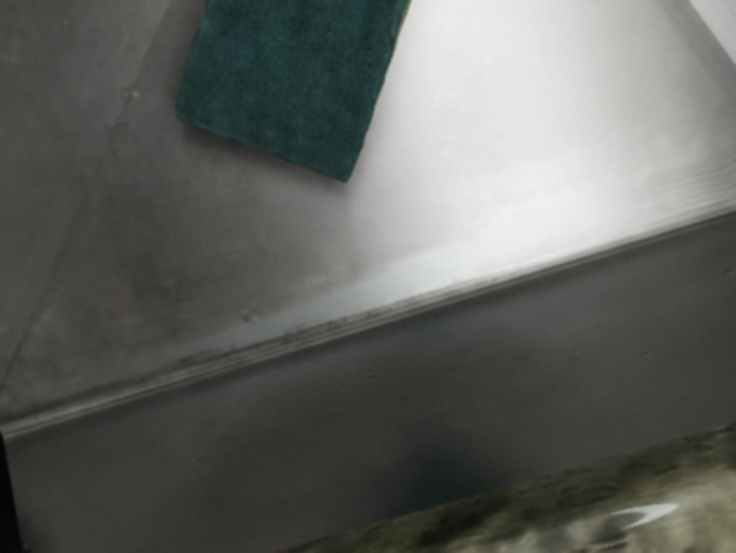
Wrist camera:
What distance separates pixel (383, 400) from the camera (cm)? 20.8
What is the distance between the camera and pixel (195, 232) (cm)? 27.0
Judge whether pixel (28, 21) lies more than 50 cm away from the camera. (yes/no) no
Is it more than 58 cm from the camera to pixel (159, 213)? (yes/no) no
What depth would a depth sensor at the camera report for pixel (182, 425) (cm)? 23.8
